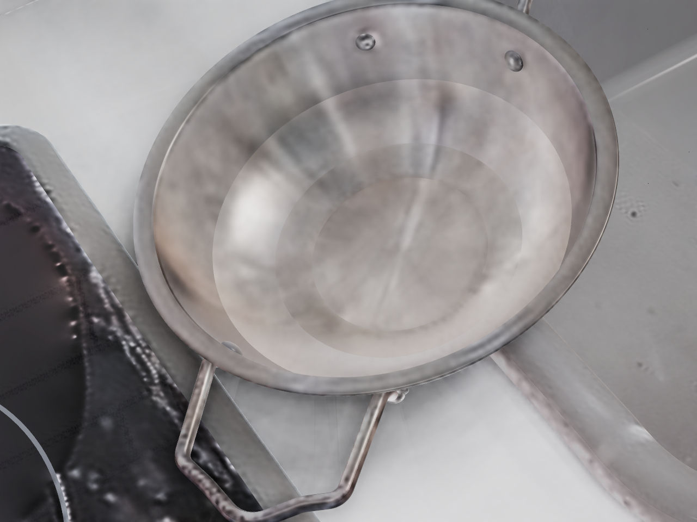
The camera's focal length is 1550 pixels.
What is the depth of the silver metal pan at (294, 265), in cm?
31.5
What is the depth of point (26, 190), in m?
0.352
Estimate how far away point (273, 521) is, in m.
0.276
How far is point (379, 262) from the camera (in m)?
0.332
